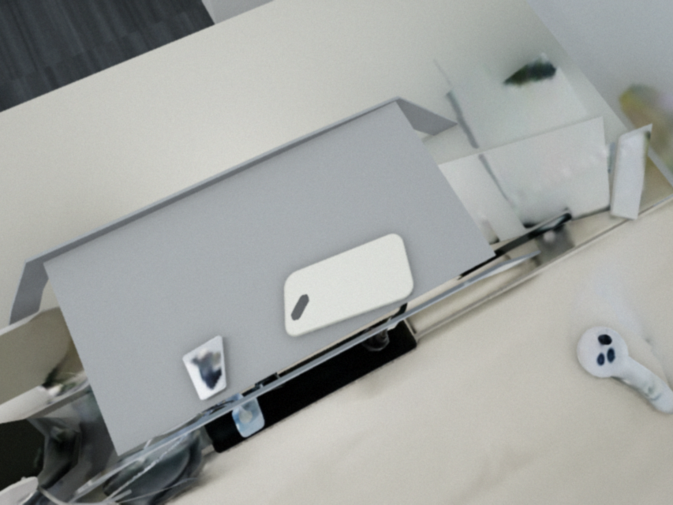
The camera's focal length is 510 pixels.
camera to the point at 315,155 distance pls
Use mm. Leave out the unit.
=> 582
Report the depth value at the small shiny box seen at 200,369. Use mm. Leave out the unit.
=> 489
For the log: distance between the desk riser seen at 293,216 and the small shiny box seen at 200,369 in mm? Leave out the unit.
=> 189
